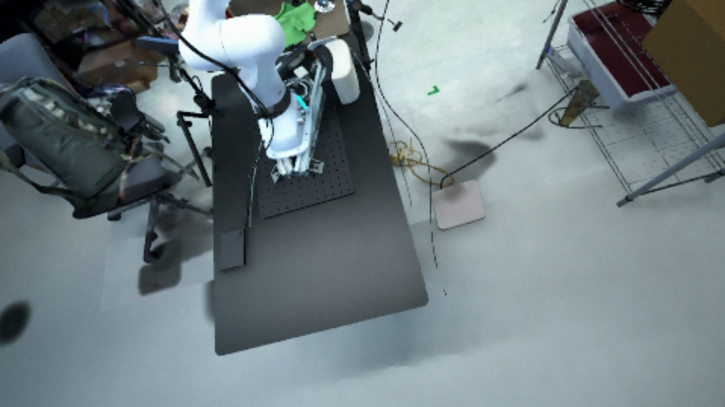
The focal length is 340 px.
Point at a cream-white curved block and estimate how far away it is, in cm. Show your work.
Location: (330, 53)
Edge pixels: (325, 39), (347, 102)
Apparent size = √((347 - 325)² + (102 - 39)²) = 67 px
True size ≈ 21.8 cm
Depth = focal length × true size / apparent size = 340 × 21.8 / 67 = 110.6 cm
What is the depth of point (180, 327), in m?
1.717
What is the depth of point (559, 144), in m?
1.743
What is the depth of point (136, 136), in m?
1.577
